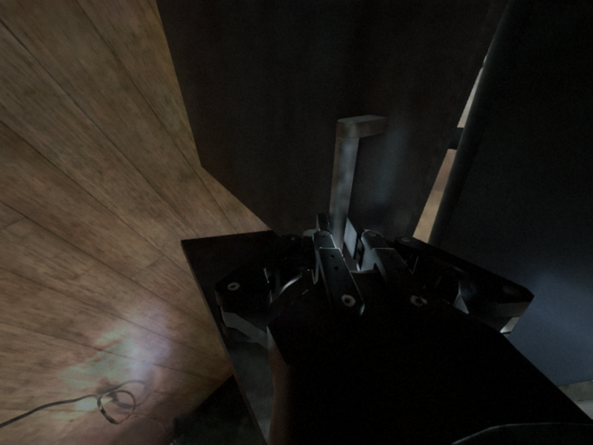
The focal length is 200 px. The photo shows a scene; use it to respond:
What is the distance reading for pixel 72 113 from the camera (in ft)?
1.59

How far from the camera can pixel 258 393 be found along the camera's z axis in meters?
0.34

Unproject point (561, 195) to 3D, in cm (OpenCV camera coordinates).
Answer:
(17.8, -1.8, 13.5)

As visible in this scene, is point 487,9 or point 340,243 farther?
point 340,243

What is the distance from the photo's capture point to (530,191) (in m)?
0.15

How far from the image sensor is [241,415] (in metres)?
1.20

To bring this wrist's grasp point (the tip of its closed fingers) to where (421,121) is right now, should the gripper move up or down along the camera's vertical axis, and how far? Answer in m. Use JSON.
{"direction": "up", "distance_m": 0.058}

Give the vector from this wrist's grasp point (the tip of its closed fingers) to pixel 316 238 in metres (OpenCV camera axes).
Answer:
(-0.020, 0.008, -0.050)

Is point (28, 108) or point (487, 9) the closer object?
point (487, 9)

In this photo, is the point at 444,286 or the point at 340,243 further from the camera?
the point at 340,243

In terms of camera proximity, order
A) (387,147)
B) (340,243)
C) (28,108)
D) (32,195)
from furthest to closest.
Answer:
(32,195) → (28,108) → (340,243) → (387,147)

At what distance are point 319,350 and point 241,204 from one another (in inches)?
33.79

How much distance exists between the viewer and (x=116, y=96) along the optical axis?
51.4 cm

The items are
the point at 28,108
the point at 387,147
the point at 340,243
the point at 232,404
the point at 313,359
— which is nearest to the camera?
the point at 313,359

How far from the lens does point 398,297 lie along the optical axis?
0.07 metres

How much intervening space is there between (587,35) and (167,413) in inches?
75.10

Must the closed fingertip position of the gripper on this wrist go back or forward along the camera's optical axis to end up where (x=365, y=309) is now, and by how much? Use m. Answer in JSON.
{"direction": "back", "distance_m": 0.095}

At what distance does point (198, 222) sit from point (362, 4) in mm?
810

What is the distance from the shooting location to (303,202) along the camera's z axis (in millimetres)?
236

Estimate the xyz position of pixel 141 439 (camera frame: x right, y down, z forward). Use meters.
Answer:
(-0.906, 1.272, 1.176)

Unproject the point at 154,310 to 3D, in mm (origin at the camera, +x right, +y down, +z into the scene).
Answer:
(-602, 370, 849)

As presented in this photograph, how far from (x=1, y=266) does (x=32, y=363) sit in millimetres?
394

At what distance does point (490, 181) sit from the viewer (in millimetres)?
162

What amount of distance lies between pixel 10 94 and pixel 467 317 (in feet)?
2.66

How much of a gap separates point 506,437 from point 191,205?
2.757 feet

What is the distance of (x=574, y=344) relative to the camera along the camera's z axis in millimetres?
185

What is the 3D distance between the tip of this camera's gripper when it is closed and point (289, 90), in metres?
0.13
